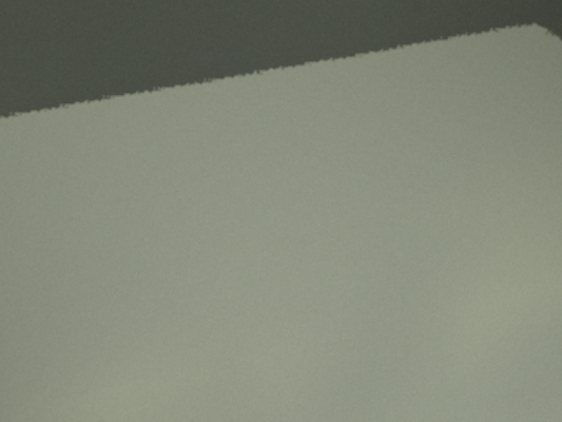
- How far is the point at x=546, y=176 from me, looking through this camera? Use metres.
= 0.175
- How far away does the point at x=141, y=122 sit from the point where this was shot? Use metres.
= 0.149
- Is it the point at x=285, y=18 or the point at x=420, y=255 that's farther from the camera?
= point at x=420, y=255
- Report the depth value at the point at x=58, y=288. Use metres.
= 0.156
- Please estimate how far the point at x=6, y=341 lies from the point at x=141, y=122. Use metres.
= 0.034
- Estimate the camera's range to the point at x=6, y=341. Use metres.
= 0.157
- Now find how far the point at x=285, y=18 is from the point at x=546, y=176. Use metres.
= 0.050
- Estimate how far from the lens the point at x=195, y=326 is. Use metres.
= 0.166
